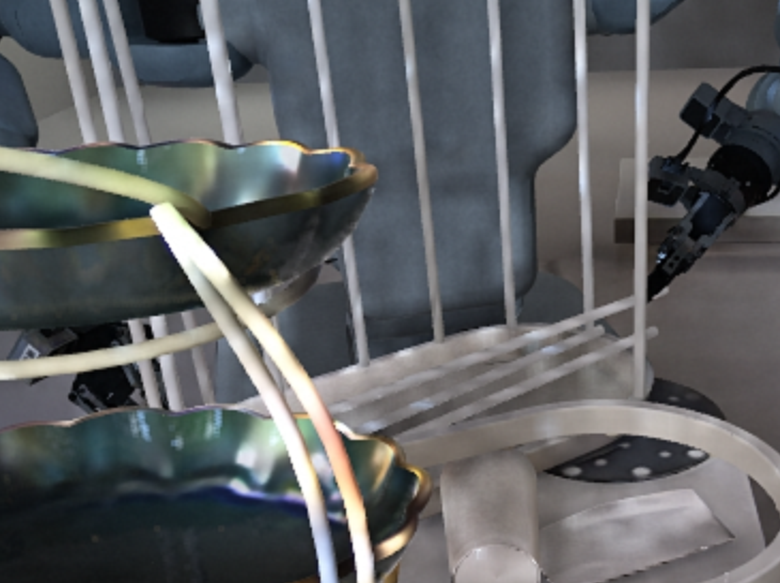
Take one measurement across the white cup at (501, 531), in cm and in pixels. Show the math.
Physical span ~ 6.2 cm
Edges: (446, 536), (538, 528)
Span in pixels = sqrt((538 - 446)**2 + (536 - 528)**2) = 92 px
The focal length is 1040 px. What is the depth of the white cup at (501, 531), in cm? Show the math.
Depth = focal length * physical span / span in pixels = 1040 * 6.2 / 92 = 70.1 cm
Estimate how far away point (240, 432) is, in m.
0.478
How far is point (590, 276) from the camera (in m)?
1.002
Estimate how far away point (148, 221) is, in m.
0.265
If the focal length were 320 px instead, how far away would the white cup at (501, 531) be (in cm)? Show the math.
Depth = focal length * physical span / span in pixels = 320 * 6.2 / 92 = 21.6 cm
